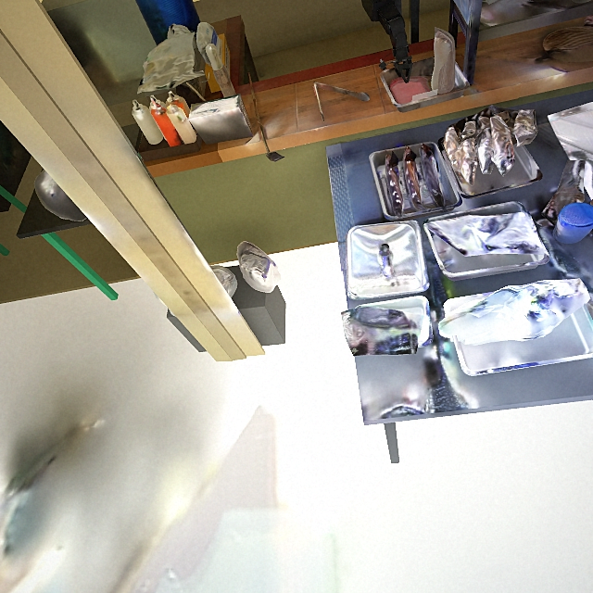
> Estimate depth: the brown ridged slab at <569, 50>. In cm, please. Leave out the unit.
192
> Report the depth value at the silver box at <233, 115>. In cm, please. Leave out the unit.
199
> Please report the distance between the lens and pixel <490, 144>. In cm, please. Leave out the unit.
175
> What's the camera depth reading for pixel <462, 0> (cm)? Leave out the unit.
179
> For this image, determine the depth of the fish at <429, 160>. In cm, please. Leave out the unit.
184
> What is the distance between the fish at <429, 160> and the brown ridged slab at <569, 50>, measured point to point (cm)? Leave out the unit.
82
